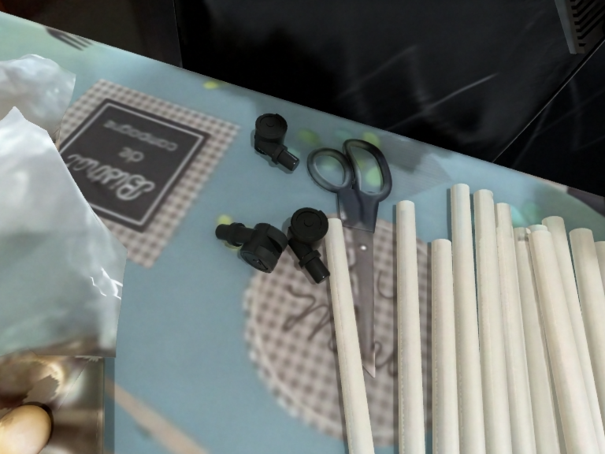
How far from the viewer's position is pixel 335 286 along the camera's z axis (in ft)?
0.84

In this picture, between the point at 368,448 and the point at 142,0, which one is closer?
the point at 368,448

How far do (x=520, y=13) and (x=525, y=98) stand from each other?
0.07 m

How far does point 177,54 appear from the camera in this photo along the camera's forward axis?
4.209 ft

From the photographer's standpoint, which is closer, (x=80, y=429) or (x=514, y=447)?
(x=80, y=429)

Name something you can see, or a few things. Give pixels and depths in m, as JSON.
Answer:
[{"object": "black caster wheel", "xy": [262, 247], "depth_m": 0.245}, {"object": "scissors", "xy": [359, 205], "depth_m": 0.300}, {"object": "cream tube", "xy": [580, 424], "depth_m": 0.219}]

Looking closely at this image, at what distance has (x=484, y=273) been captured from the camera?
0.28 m

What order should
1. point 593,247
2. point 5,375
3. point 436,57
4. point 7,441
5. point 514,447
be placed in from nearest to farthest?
point 7,441 < point 5,375 < point 514,447 < point 593,247 < point 436,57

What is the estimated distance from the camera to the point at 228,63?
38.2cm

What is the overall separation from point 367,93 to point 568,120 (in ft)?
0.75

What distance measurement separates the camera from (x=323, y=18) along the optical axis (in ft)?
1.12

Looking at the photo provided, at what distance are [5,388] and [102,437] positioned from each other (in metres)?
0.07

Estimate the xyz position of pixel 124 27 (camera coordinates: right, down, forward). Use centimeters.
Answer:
(-59.2, -66.2, 106.6)

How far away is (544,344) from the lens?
25.6 cm

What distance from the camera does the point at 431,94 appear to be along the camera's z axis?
0.35 m

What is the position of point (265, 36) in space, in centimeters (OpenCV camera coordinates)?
(-4.1, -20.6, 36.2)

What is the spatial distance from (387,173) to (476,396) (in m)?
0.19

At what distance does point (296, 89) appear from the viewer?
39.7 cm
